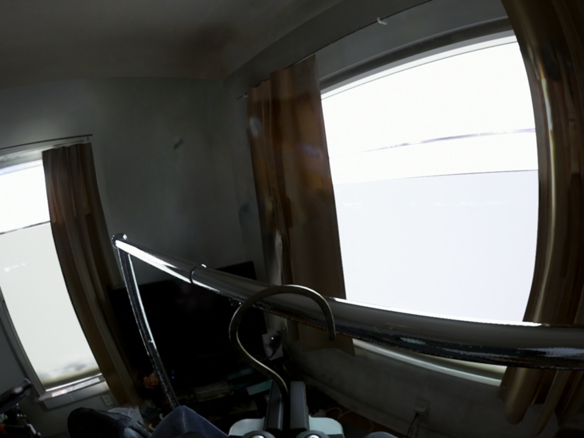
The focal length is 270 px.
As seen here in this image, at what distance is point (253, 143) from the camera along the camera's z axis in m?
1.59

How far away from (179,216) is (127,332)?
0.93 meters

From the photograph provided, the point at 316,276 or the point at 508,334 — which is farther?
the point at 316,276

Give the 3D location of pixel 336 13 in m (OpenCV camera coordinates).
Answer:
(0.239, -1.117, 1.176)

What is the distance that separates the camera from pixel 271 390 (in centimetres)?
9.9

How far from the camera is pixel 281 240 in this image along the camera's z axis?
1.55 meters

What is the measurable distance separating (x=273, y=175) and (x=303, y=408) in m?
1.45

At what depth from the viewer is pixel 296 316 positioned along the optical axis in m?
0.15

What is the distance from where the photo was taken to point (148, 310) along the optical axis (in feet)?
4.87

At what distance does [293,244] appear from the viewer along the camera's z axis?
1.44m

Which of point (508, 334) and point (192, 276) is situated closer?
point (508, 334)

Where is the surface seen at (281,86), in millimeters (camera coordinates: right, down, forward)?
(-55, -708, 1339)

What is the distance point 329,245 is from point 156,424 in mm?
1521

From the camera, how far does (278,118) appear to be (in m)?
1.35

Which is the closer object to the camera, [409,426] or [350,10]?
[350,10]

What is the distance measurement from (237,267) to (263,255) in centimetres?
18.2

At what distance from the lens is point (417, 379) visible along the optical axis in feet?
3.74
